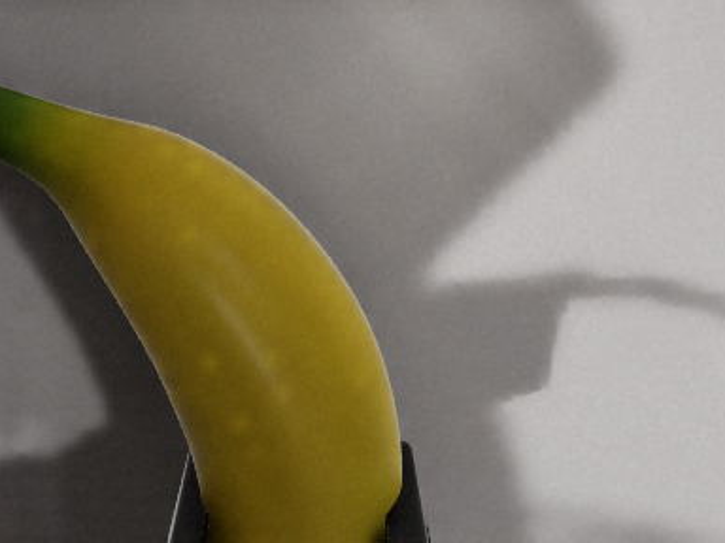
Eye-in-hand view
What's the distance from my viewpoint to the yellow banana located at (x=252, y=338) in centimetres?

The z-distance from the camera to the yellow banana located at (x=252, y=338) is 10 cm.

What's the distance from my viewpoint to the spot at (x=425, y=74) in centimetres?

The z-distance from the camera to the spot at (x=425, y=74) is 13 cm.

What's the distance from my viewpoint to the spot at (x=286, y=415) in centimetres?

The z-distance from the camera to the spot at (x=286, y=415) is 10 cm.

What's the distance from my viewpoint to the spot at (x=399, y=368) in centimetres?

The z-distance from the camera to the spot at (x=399, y=368) is 16 cm.

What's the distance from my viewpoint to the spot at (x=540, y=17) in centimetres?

The z-distance from the camera to the spot at (x=540, y=17) is 13 cm.

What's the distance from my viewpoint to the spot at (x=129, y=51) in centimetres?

The z-distance from the camera to the spot at (x=129, y=51) is 13 cm.

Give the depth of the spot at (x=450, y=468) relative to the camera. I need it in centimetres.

Measured from the camera, the spot at (x=450, y=468) is 18 cm away.

